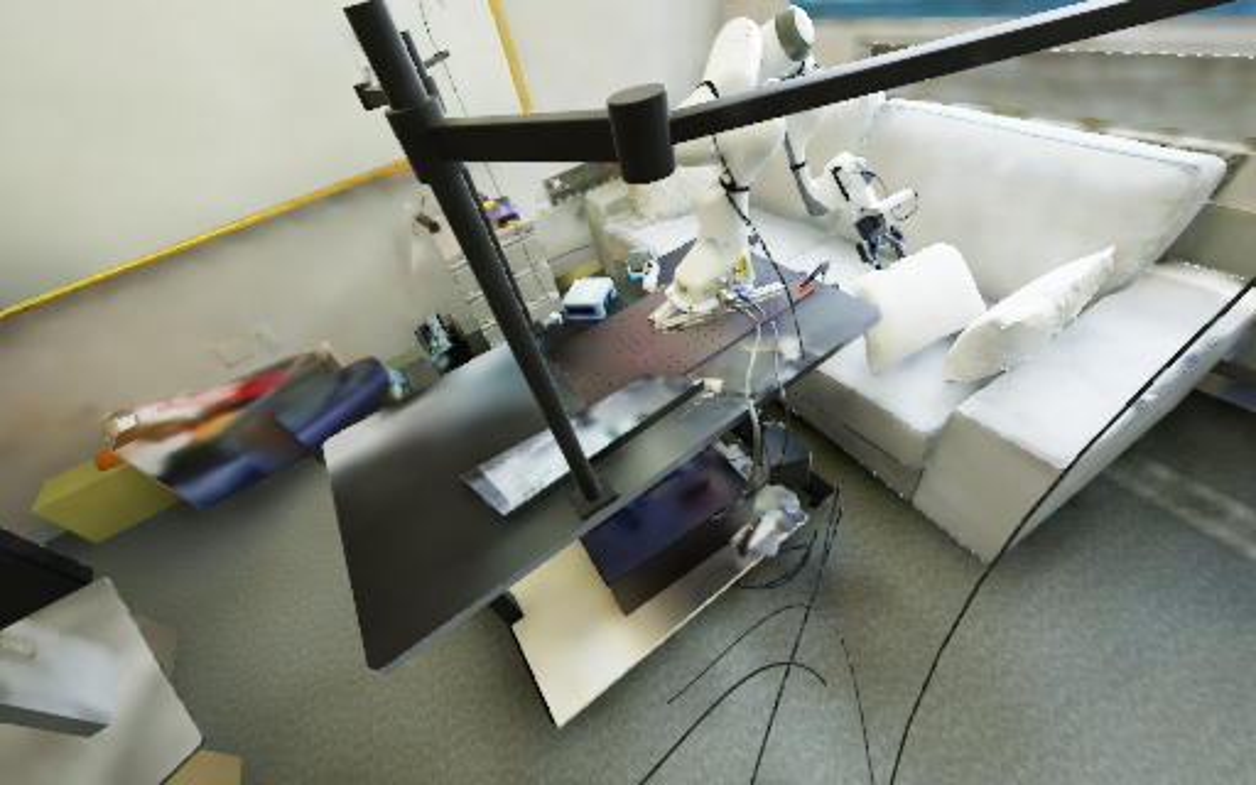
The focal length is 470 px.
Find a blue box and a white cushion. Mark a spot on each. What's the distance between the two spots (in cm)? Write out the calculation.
Blue box: at (597, 300), depth ≈ 121.8 cm
White cushion: at (928, 312), depth ≈ 129.5 cm
Offset across the image ≈ 91.1 cm
Depth offset = 129.5 - 121.8 = 7.7 cm
Total distance = sqrt(offset across the image^2 + depth offset^2) = sqrt(91.1^2 + 7.7^2) = 91.4 cm
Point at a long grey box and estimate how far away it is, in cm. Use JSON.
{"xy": [648, 391], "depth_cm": 97.3}
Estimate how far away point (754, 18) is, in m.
2.32
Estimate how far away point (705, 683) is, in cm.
125.8
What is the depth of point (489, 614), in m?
1.51
